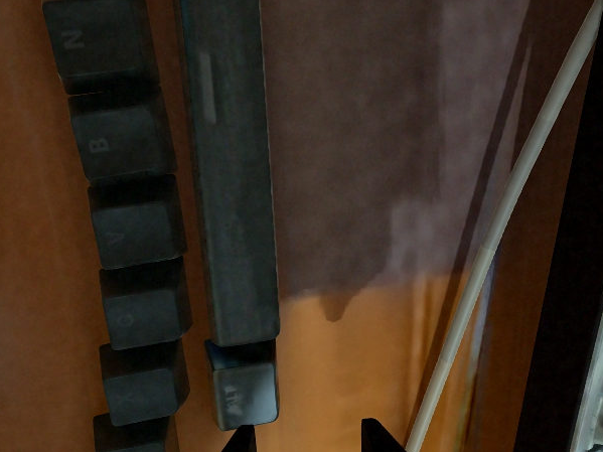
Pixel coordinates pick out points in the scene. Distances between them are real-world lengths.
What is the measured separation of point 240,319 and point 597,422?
0.309ft

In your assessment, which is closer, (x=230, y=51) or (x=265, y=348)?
(x=230, y=51)

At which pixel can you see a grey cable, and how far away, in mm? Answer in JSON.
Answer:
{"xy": [508, 195], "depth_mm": 125}

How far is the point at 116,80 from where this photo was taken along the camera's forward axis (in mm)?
90

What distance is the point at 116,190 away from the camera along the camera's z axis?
0.10m

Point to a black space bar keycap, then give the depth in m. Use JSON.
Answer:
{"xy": [214, 8], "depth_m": 0.090}

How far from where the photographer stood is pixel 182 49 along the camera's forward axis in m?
0.09

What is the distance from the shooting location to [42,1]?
0.08 m

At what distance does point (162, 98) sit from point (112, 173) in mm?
19

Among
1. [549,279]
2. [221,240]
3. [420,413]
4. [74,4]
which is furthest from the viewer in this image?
[420,413]

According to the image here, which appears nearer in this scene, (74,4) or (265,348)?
(74,4)

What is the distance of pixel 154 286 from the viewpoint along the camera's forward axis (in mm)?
100

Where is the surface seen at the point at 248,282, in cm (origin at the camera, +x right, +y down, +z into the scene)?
(-1.2, 1.2, 10.7)

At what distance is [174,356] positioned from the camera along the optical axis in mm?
107

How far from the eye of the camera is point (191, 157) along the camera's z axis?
103 mm

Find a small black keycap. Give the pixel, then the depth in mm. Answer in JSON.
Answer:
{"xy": [91, 22], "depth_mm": 84}

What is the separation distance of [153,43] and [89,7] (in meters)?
0.01

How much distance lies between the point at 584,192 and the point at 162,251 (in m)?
0.10

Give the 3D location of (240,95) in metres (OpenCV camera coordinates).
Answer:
(-0.012, -0.026, 0.095)

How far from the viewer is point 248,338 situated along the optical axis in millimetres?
111
